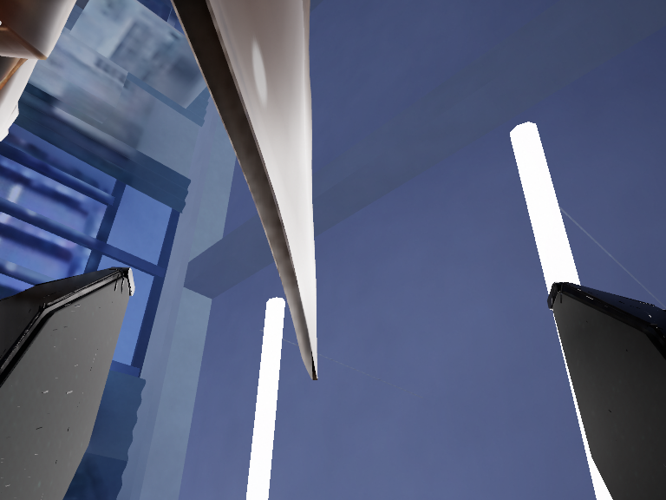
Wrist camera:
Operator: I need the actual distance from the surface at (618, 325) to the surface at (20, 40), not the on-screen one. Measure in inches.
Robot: 40.0 inches.
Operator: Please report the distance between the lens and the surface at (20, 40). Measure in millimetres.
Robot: 874 millimetres.
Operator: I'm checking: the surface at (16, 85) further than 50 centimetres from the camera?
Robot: Yes.
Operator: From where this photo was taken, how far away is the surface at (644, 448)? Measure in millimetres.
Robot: 77 millimetres.
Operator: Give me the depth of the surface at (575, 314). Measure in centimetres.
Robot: 9.8 centimetres.
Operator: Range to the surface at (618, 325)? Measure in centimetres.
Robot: 8.4 centimetres.
